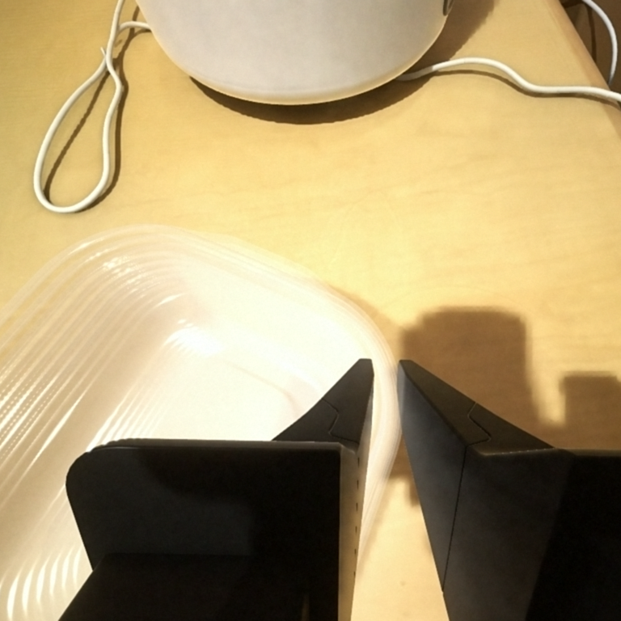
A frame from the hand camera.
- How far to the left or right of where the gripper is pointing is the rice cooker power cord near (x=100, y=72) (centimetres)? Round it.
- left: 24 centimetres
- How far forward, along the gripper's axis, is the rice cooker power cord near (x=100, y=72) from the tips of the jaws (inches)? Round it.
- 10 inches
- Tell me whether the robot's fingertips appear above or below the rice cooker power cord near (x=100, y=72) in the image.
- below
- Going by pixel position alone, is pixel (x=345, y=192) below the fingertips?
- no
